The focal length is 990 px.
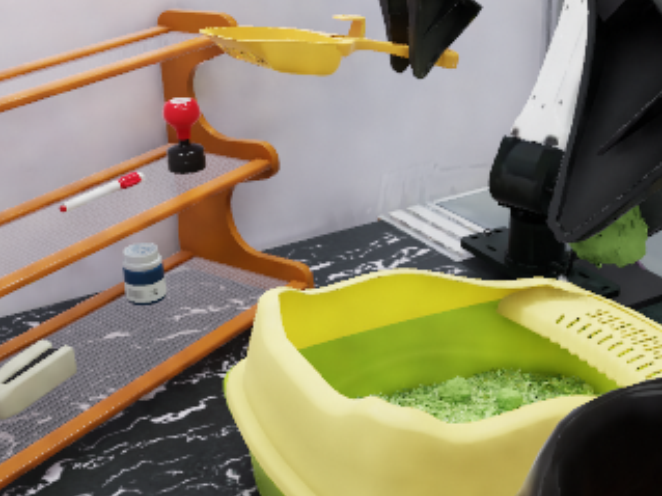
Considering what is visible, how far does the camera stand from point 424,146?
1338mm

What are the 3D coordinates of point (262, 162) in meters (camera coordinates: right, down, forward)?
(-0.073, -0.090, 1.046)

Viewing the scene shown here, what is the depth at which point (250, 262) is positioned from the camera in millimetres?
1125

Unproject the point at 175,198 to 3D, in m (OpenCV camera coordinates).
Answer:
(-0.153, -0.049, 0.959)

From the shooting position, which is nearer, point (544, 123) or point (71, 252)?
point (71, 252)

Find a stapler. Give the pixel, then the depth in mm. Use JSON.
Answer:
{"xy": [13, 389], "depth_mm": 857}

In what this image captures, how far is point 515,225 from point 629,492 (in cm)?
74.3

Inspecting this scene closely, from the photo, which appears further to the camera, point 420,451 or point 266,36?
point 266,36

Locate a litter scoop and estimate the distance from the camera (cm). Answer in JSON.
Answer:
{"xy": [272, 46], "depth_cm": 77.3}

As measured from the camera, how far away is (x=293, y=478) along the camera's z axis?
0.66m

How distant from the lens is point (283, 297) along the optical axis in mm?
790

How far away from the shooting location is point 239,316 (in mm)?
1017

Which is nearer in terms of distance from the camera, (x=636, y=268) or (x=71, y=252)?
(x=71, y=252)

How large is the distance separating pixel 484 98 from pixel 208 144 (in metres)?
0.45

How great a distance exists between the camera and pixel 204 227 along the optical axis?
3.766 feet

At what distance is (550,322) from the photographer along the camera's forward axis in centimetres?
86.0

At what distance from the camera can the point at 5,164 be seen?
1054 millimetres

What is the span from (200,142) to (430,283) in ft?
1.20

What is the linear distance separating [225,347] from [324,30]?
419 mm
